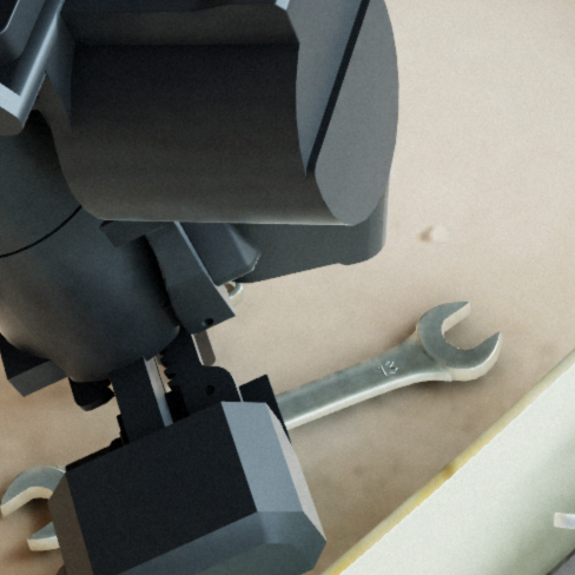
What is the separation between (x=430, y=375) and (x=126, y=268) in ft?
0.501

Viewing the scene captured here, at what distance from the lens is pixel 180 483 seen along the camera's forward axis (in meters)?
0.603

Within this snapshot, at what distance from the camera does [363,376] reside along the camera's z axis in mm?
733

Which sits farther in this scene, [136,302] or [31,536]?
[31,536]

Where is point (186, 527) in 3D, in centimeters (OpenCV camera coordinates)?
(-2.4, 5.8, 59.6)

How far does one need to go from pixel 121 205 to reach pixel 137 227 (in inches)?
2.04

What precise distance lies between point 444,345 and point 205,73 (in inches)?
9.22

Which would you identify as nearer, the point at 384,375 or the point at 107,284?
the point at 107,284

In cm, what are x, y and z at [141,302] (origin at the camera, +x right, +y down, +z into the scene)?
(-3.7, 0.4, 61.8)

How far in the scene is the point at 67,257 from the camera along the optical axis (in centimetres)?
59.1

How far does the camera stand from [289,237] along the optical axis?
617mm

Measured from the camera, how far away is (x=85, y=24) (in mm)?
526

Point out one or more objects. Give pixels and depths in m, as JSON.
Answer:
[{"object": "silver open end wrench", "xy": [429, 364], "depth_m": 0.733}]

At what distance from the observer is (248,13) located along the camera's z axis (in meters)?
0.509

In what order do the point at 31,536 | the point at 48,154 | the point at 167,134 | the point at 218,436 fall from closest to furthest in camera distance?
the point at 167,134 < the point at 48,154 < the point at 218,436 < the point at 31,536

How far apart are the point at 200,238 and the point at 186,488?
2.44 inches

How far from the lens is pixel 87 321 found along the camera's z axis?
61.3 centimetres

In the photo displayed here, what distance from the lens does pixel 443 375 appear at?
73.1 cm
